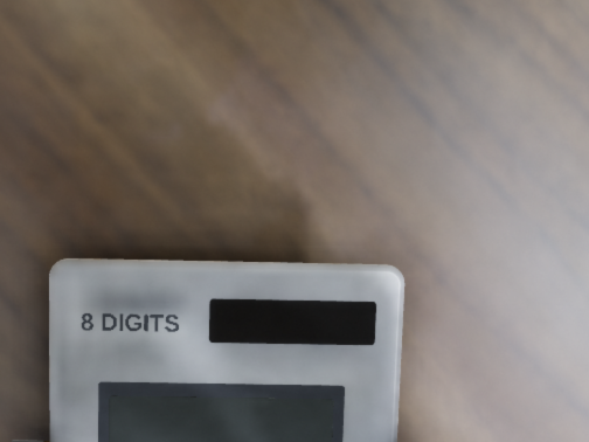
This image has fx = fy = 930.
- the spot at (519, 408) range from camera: 17.1 cm
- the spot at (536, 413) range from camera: 17.1 cm
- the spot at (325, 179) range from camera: 16.2 cm
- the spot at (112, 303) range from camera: 14.0 cm
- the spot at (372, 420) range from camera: 14.5 cm
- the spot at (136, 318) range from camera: 14.1 cm
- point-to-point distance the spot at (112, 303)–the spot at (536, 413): 8.1 cm
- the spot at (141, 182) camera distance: 16.0 cm
